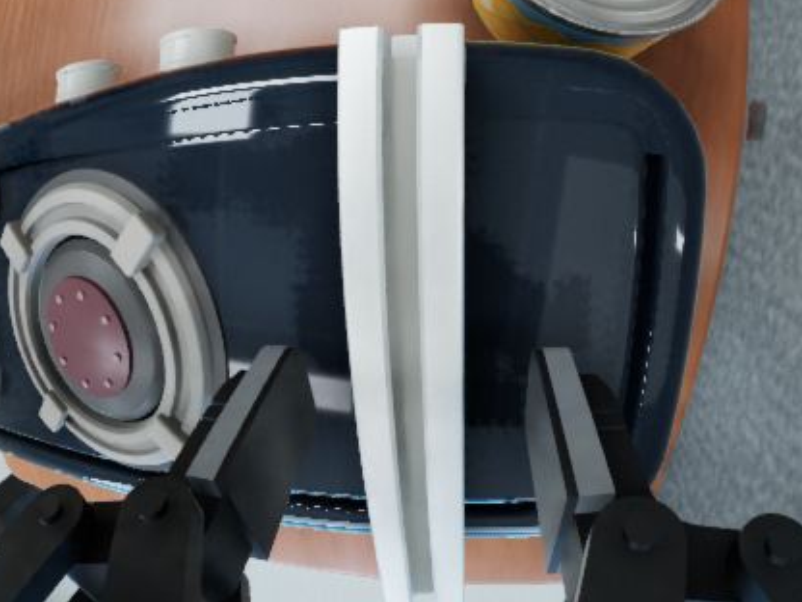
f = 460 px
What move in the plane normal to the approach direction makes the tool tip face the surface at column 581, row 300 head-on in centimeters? The horizontal and vertical correction to target the surface at column 581, row 300 is 3.6 centimeters to the right and 1.1 centimeters up.
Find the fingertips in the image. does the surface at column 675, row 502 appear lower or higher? The surface at column 675, row 502 is lower in the image.
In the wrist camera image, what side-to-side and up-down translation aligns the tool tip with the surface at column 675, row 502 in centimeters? To aim the arm at the surface at column 675, row 502, jog it 10.2 centimeters to the right and 10.4 centimeters down.
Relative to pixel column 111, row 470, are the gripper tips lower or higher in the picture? The gripper tips are higher in the picture.
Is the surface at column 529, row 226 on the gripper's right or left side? To grasp the surface at column 529, row 226, the jaws have to slide right.
